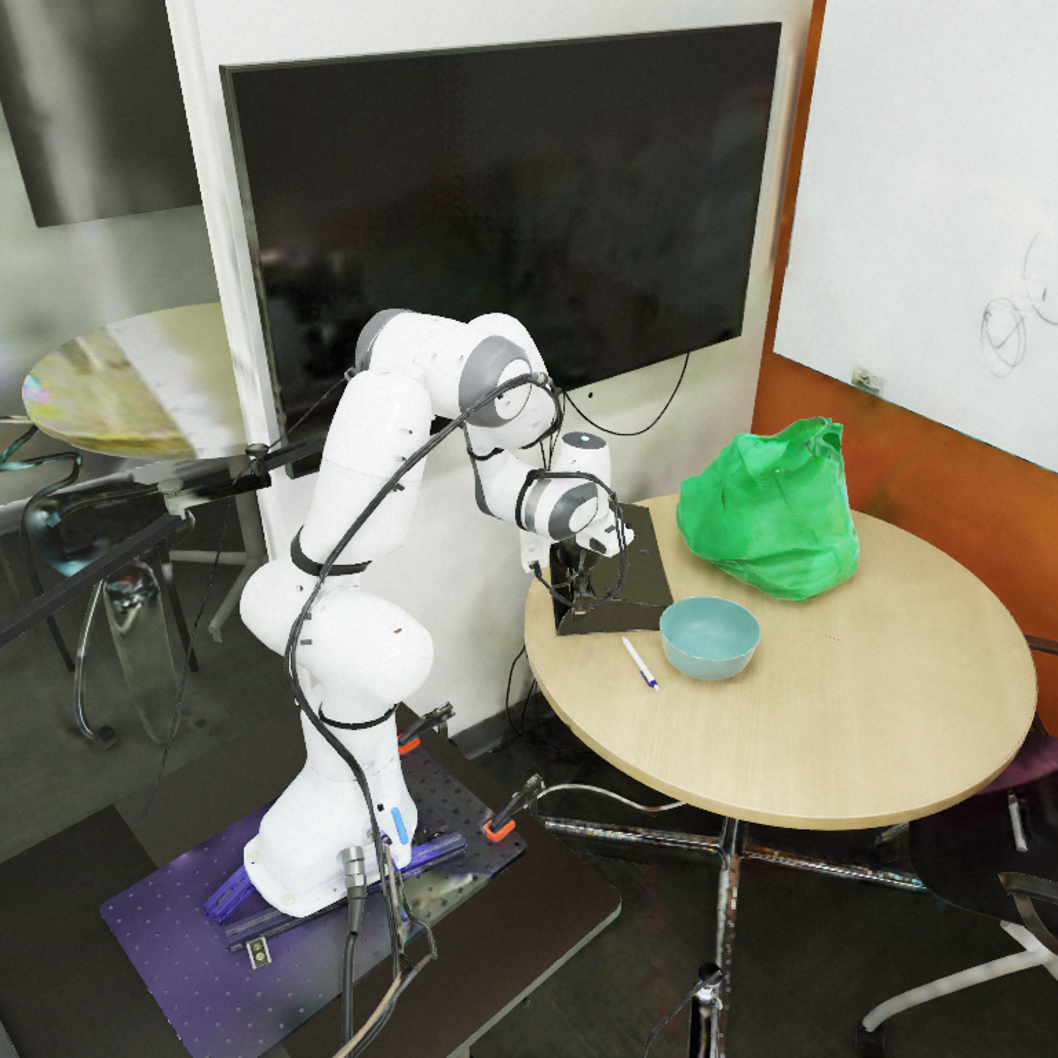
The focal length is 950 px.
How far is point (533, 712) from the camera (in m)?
2.500
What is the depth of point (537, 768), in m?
2.394
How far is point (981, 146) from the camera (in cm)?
175.3
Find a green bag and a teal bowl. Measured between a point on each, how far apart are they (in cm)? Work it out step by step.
Green bag: pixel (792, 536), depth ≈ 171.6 cm
Teal bowl: pixel (700, 641), depth ≈ 167.8 cm
Gap in the image plane ≈ 25.4 cm
Depth gap = 171.6 - 167.8 = 3.8 cm
Total distance = sqrt(gap in the image plane^2 + depth gap^2) = sqrt(25.4^2 + 3.8^2) = 25.7 cm
